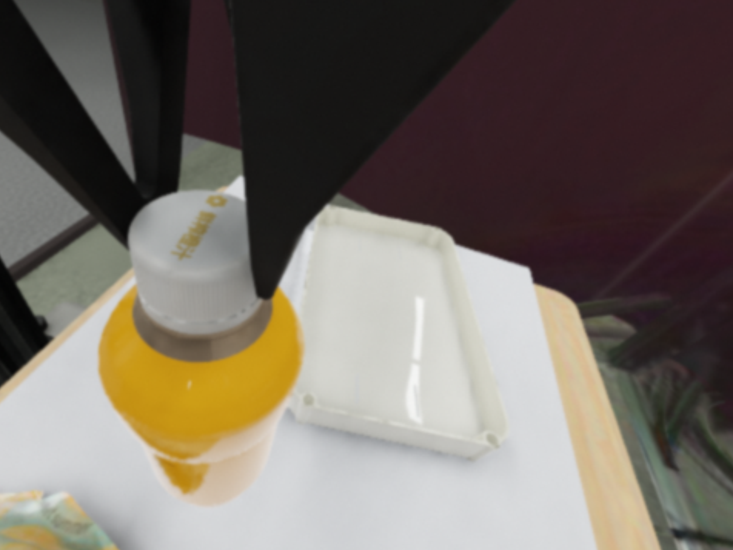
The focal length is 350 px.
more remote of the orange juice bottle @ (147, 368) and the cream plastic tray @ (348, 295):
the cream plastic tray
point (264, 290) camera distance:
7.2 cm
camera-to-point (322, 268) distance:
46.3 cm
